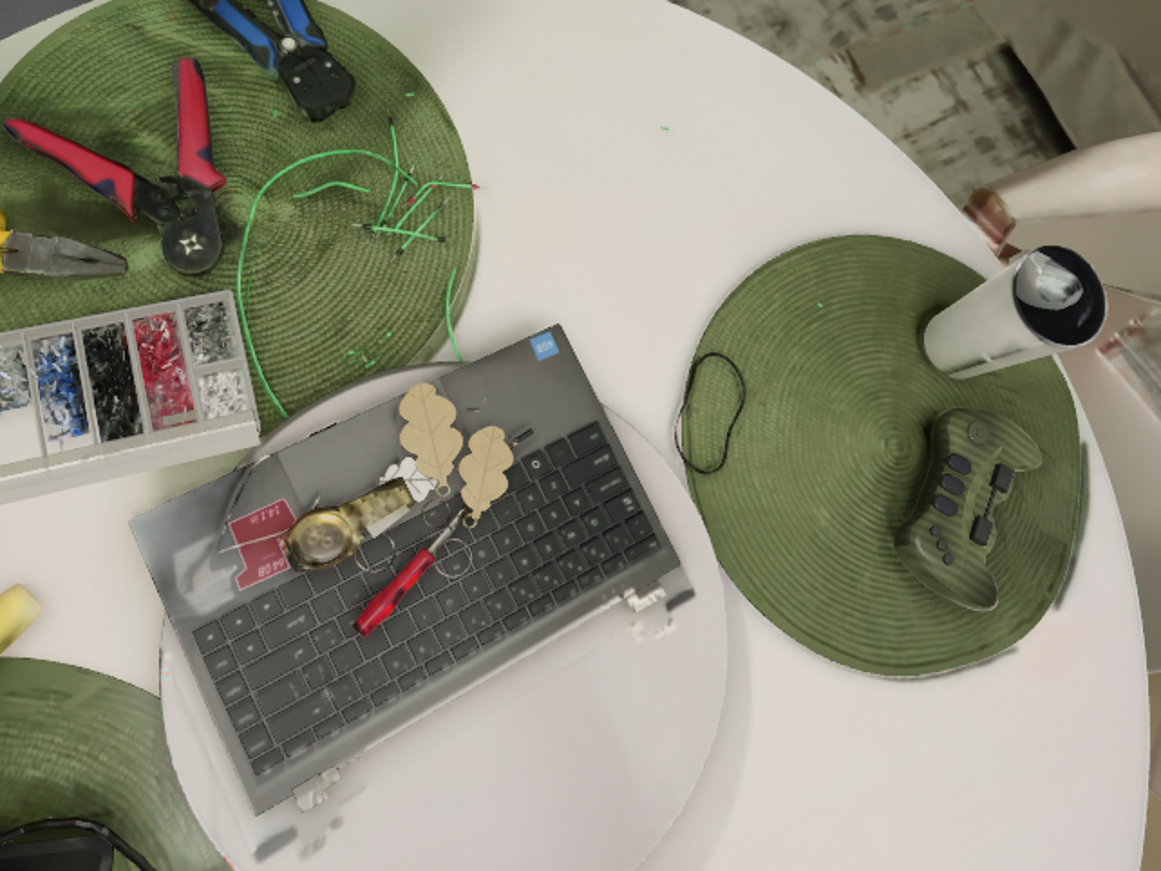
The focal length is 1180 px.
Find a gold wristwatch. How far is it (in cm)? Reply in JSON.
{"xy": [324, 526], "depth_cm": 81.6}
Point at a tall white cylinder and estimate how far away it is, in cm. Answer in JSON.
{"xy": [1071, 313], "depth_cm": 96.1}
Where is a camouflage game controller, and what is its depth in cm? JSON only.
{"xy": [966, 533], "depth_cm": 96.8}
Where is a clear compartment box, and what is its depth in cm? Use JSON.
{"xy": [15, 450], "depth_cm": 83.2}
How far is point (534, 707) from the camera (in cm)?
85.1
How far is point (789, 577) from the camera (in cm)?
95.8
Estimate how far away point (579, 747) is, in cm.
85.2
